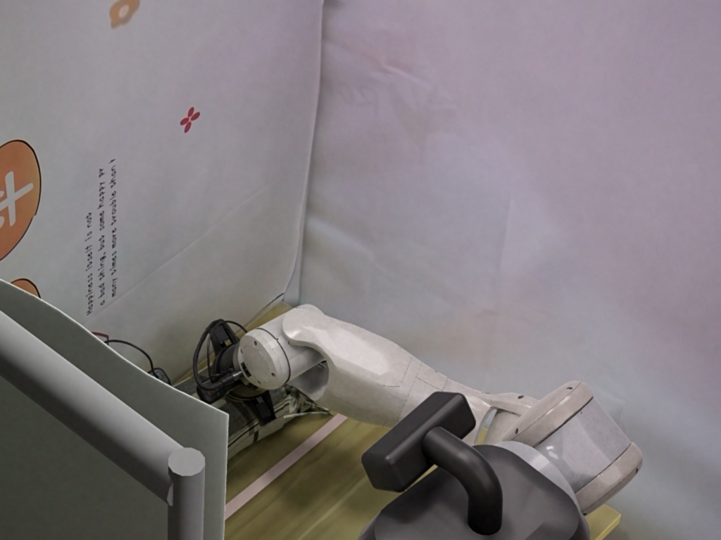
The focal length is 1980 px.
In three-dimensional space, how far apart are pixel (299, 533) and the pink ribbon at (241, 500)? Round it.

0.1 m.

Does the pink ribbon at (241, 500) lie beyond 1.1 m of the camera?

Yes.

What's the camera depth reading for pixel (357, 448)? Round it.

2.7 m.

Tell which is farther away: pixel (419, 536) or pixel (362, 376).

Pixel (362, 376).

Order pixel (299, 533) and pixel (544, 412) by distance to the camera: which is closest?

Pixel (544, 412).

